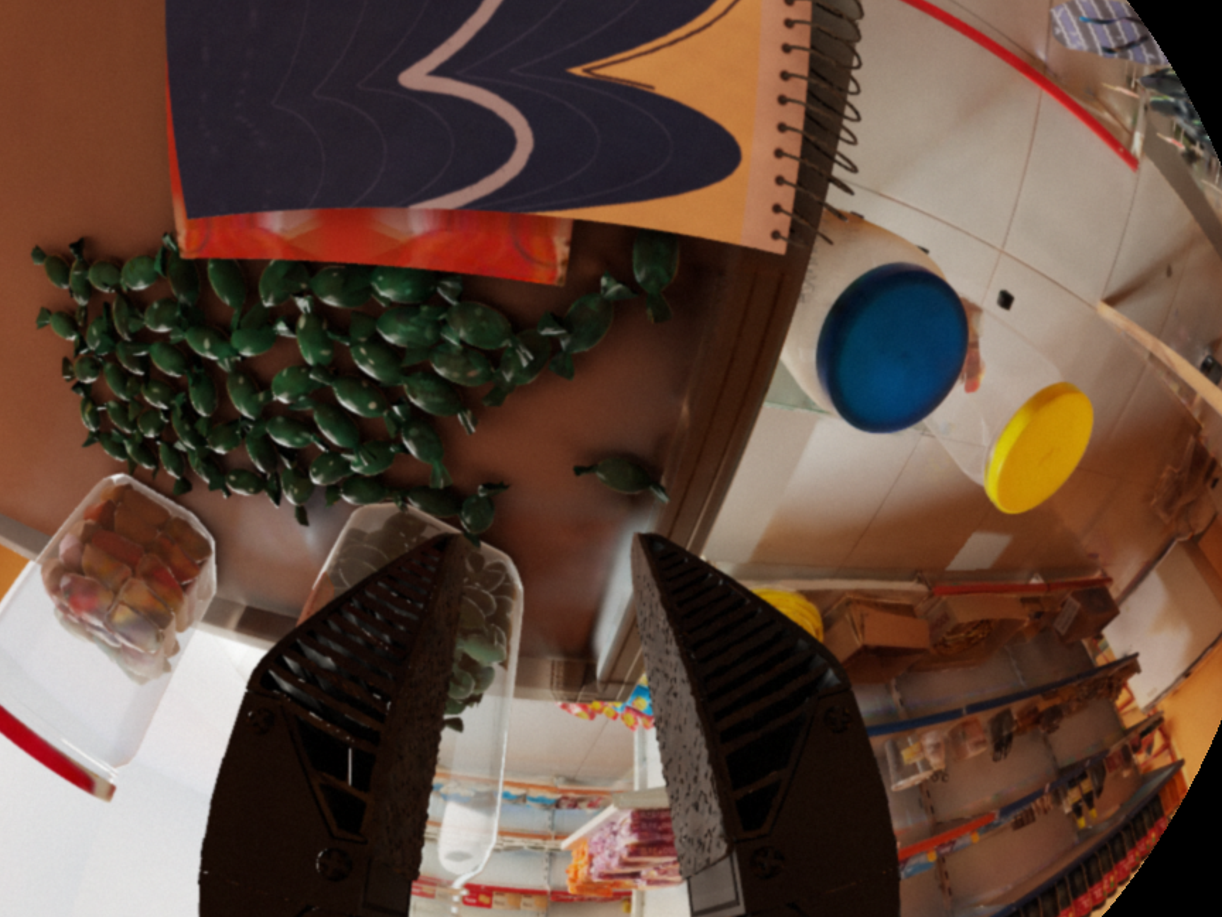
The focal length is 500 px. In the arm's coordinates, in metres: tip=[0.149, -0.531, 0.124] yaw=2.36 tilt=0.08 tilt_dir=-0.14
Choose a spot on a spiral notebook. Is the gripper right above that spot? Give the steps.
Spiral notebook: pixel (443, 45)
Spot straight below the gripper: (562, 341)
Error right in the image: about -0.034 m
Error up in the image: about 0.108 m
Image right, in the arm's axes = (cos(yaw), sin(yaw)) = (cos(2.36), sin(2.36)) = (-0.710, 0.704)
Image up, in the arm's axes = (-sin(yaw), cos(yaw)) = (-0.704, -0.710)
Move = error right * image right + error up * image up = -0.034 * (-0.710, 0.704) + 0.108 * (-0.704, -0.710) = (-0.052, -0.101) m
Goal = tip + move = (0.149, -0.531) + (-0.052, -0.101) = (0.097, -0.632) m
Distance to move = sqrt((-0.052)^2 + (-0.101)^2) = 0.114 m
Lined up (within 0.02 m)? 0.114 >= 0.02, so no
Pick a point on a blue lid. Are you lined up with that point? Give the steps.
Blue lid: pixel (866, 341)
Spot straight below the gripper: (562, 341)
Error right in the image: about 0.185 m
Error up in the image: about -0.021 m
Image right, in the arm's axes = (cos(yaw), sin(yaw)) = (cos(2.36), sin(2.36)) = (-0.710, 0.704)
Image up, in the arm's axes = (-sin(yaw), cos(yaw)) = (-0.704, -0.710)
Move = error right * image right + error up * image up = 0.185 * (-0.710, 0.704) + (-0.021) * (-0.704, -0.710) = (-0.117, 0.145) m
Goal = tip + move = (0.149, -0.531) + (-0.117, 0.145) = (0.032, -0.386) m
Distance to move = sqrt((-0.117)^2 + 0.145^2) = 0.186 m
Lined up (within 0.02 m)? 0.186 >= 0.02, so no
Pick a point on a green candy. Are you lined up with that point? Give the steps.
Green candy: pixel (598, 314)
Spot straight below the gripper: (562, 341)
Error right in the image: about 0.013 m
Error up in the image: about 0.013 m
Image right, in the arm's axes = (cos(yaw), sin(yaw)) = (cos(2.36), sin(2.36)) = (-0.710, 0.704)
Image up, in the arm's axes = (-sin(yaw), cos(yaw)) = (-0.704, -0.710)
Move = error right * image right + error up * image up = 0.013 * (-0.710, 0.704) + 0.013 * (-0.704, -0.710) = (-0.018, 0.000) m
Goal = tip + move = (0.149, -0.531) + (-0.018, 0.000) = (0.131, -0.531) m
Distance to move = sqrt((-0.018)^2 + 0.000^2) = 0.018 m
Lined up (within 0.02 m)? 0.018 < 0.02, so yes
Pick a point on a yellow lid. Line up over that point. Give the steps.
Yellow lid: pixel (1019, 477)
Spot straight below the gripper: (562, 341)
Error right in the image: about 0.357 m
Error up in the image: about -0.095 m
Image right, in the arm's axes = (cos(yaw), sin(yaw)) = (cos(2.36), sin(2.36)) = (-0.710, 0.704)
Image up, in the arm's axes = (-sin(yaw), cos(yaw)) = (-0.704, -0.710)
Move = error right * image right + error up * image up = 0.357 * (-0.710, 0.704) + (-0.095) * (-0.704, -0.710) = (-0.187, 0.319) m
Goal = tip + move = (0.149, -0.531) + (-0.187, 0.319) = (-0.038, -0.212) m
Distance to move = sqrt((-0.187)^2 + 0.319^2) = 0.370 m
Lined up before the move (within 0.02 m)? 0.370 >= 0.02, so no
